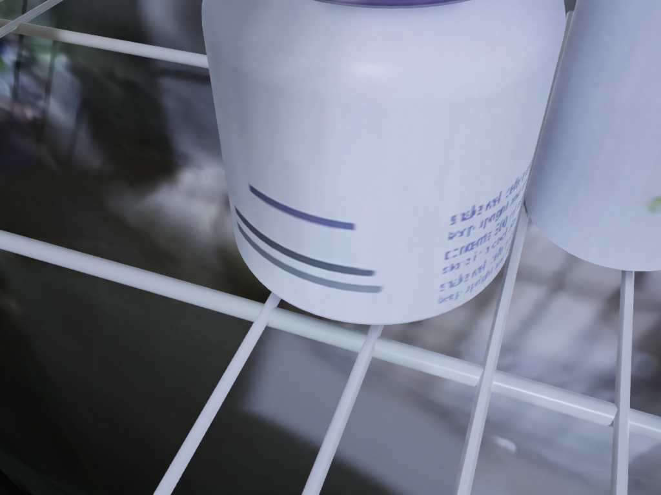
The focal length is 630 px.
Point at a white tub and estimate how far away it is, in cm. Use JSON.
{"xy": [408, 152], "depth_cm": 11.5}
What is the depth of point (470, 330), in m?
0.444
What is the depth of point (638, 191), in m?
0.146
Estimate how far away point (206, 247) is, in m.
0.507
